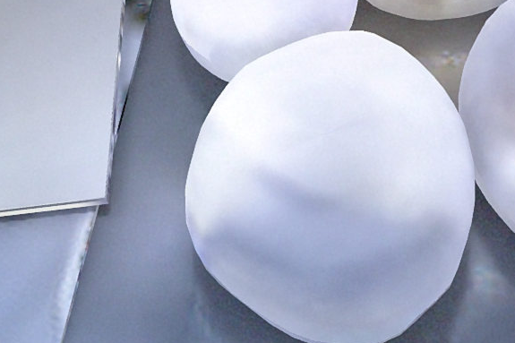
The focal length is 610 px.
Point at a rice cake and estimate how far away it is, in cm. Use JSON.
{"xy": [294, 212], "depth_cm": 17.4}
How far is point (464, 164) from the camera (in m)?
0.18
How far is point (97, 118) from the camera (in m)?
0.26
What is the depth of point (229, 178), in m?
0.19
